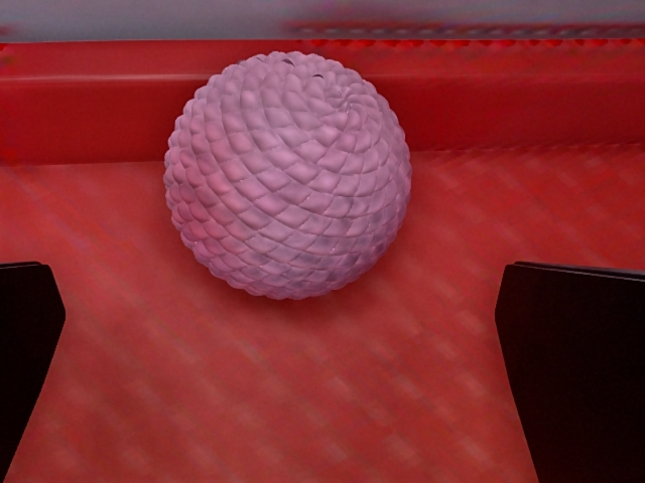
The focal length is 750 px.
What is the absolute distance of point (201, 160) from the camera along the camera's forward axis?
0.108 m

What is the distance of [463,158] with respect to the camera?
146 mm

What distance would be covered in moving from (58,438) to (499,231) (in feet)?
0.287

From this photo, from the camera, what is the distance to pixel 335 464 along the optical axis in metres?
0.127

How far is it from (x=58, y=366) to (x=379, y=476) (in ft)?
0.195

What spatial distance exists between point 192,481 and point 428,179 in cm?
7.0

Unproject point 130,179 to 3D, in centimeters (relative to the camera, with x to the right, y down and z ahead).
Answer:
(-3.7, -1.2, 14.4)

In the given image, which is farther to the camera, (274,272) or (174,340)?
(174,340)

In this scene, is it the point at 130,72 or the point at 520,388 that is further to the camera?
the point at 130,72

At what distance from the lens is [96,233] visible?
14.1cm

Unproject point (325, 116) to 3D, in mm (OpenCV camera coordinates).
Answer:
(0, -18, 108)

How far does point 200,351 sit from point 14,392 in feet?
0.129

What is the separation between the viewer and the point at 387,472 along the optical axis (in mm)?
126

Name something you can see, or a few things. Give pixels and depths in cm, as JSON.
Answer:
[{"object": "pink ball", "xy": [270, 199], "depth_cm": 10.5}]

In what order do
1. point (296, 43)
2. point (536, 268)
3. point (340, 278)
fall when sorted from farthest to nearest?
point (296, 43) → point (340, 278) → point (536, 268)

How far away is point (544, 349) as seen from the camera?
93 mm

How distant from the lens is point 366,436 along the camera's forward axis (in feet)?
0.421

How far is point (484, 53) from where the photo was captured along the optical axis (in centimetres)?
13.6
